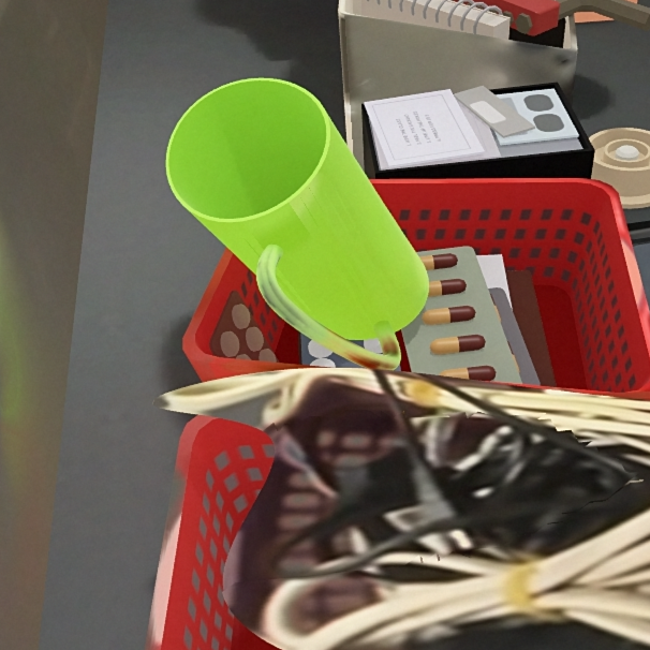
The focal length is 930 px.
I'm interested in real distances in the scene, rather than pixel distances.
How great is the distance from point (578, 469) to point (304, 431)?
0.08 metres

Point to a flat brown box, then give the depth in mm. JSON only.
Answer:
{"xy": [532, 331], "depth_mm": 379}

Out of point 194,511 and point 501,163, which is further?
point 501,163

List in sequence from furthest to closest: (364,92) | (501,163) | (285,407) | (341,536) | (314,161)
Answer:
(364,92) → (501,163) → (314,161) → (285,407) → (341,536)

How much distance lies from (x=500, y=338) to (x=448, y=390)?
2.72 inches

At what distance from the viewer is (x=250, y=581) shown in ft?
0.83

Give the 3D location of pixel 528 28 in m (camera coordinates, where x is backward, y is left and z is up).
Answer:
(-0.455, -0.096, 0.141)

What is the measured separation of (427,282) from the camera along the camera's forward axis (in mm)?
373

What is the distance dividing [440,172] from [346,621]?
0.750 ft

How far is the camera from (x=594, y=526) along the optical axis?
0.26 m

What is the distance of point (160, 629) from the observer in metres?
0.25

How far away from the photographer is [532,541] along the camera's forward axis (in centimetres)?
25.9

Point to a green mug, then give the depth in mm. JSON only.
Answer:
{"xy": [293, 206], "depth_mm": 291}

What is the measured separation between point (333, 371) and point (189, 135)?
0.395 ft

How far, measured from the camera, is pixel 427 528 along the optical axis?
0.867 feet

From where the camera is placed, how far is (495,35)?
18.03 inches

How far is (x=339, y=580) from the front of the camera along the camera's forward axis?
9.93 inches

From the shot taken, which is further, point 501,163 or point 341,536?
point 501,163

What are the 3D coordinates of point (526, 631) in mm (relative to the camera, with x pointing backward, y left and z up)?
(-240, -51, -77)
